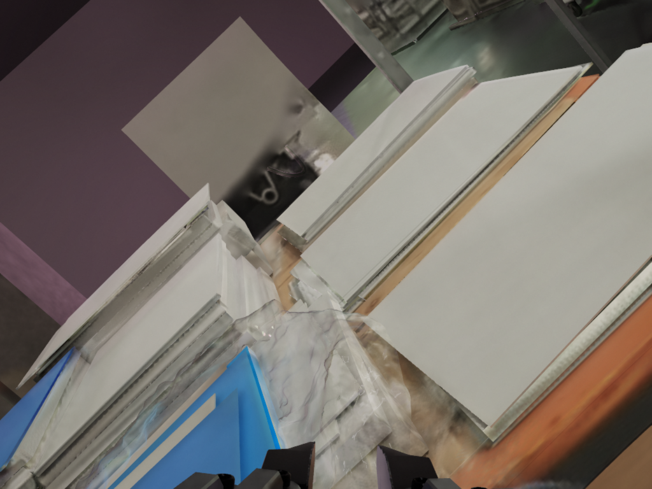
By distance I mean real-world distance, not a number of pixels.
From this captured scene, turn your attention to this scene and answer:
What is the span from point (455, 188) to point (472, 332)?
275mm

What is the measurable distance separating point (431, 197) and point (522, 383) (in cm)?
38.2

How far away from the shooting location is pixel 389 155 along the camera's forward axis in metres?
1.009

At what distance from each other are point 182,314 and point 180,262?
331mm

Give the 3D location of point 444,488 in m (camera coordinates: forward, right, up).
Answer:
(0.144, 0.025, -0.051)

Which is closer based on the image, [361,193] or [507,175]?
[507,175]

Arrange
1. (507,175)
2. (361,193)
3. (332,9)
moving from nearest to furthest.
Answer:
(507,175) → (361,193) → (332,9)

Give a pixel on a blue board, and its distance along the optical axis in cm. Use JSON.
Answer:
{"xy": [17, 421], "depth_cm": 84.1}

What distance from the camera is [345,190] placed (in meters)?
1.020

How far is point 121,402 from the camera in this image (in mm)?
673

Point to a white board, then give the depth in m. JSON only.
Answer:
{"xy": [486, 329], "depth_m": 0.453}

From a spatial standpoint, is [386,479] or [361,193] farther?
[361,193]

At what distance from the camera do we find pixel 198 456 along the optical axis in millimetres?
486

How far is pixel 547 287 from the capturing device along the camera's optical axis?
1.436ft

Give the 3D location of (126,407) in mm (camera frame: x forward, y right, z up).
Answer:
(674, -195, -159)

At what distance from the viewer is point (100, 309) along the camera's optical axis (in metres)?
1.024

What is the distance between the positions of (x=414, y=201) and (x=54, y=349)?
23.32 inches

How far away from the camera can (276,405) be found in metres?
0.515

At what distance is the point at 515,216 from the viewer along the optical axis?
0.550m
